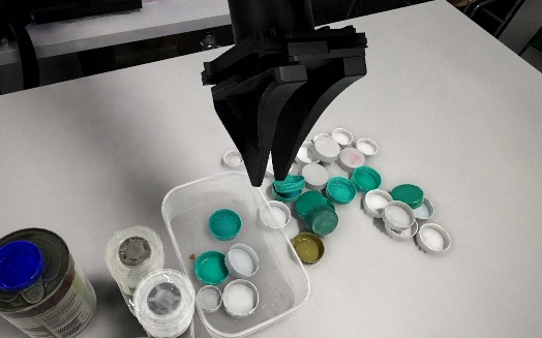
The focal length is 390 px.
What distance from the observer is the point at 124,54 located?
1.075 m

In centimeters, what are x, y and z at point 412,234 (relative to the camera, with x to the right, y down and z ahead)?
(18.4, 8.5, 51.9)

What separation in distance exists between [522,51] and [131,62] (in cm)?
121.3

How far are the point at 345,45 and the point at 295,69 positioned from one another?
0.163ft

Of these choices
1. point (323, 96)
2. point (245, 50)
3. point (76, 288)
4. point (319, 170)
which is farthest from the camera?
point (319, 170)

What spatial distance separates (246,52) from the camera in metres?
0.244

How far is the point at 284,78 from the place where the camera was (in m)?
0.226

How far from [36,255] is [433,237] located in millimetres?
461

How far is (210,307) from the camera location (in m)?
0.419

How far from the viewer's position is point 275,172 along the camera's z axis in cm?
33.5

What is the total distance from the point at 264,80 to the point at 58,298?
0.251 m

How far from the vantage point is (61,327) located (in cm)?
35.0

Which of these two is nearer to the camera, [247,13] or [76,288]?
[247,13]

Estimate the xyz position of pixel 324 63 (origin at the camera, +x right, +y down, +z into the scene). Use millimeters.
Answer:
(34, -69, 258)

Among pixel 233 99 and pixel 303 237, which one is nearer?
pixel 233 99

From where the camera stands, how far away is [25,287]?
0.301 meters

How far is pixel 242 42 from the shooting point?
0.808ft
